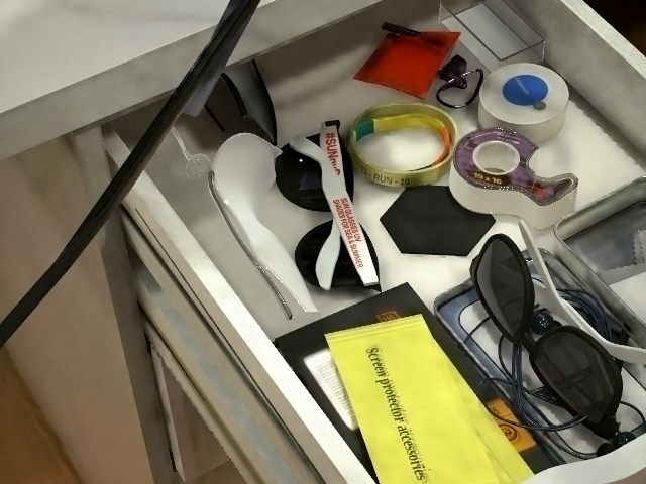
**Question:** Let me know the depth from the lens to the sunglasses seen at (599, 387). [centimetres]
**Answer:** 84.4

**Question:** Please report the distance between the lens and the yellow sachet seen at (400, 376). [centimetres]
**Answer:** 87.6

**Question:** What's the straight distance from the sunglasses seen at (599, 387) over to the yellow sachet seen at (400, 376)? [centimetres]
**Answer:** 11.0

